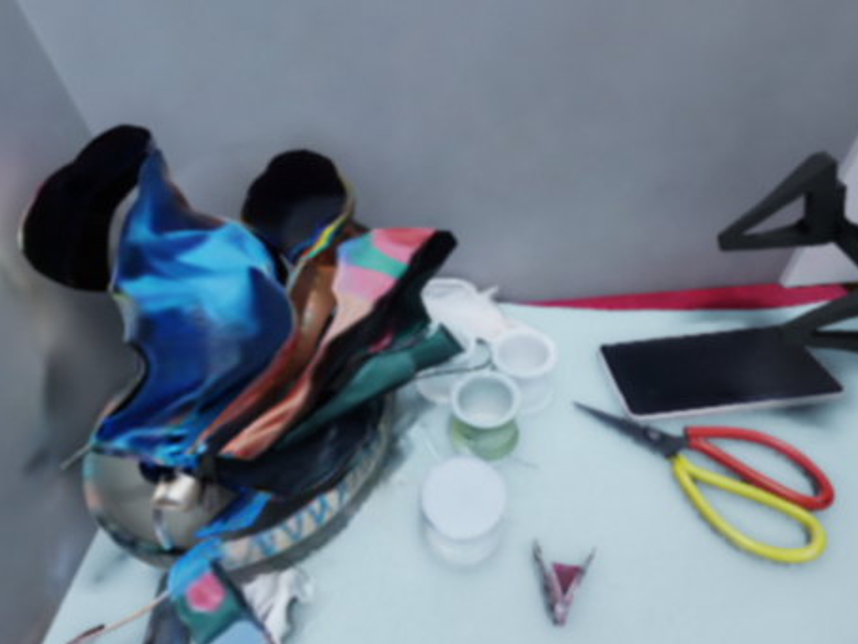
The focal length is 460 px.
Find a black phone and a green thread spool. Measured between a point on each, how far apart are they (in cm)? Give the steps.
Black phone: at (747, 364), depth: about 36.6 cm
Green thread spool: at (485, 394), depth: about 33.8 cm
Gap in the image plane: about 20.9 cm
Depth gap = 36.6 - 33.8 = 2.8 cm
Straight-line distance = sqrt(gap in the image plane^2 + depth gap^2) = sqrt(20.9^2 + 2.8^2) = 21.1 cm
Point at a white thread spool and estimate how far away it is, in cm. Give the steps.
Location: (461, 540)
Edges: (447, 456), (481, 564)
Apparent span = sqrt((481 - 447)^2 + (564 - 456)^2) = 113 px
Physical span: about 6.6 cm
Distance from the camera = focal length * physical span / apparent span = 460 * 6.6 / 113 = 26.9 cm
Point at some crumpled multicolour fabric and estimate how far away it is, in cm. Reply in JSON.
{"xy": [211, 345], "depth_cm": 23.0}
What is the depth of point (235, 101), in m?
0.314
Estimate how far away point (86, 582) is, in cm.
27.6
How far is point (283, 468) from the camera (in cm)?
26.2
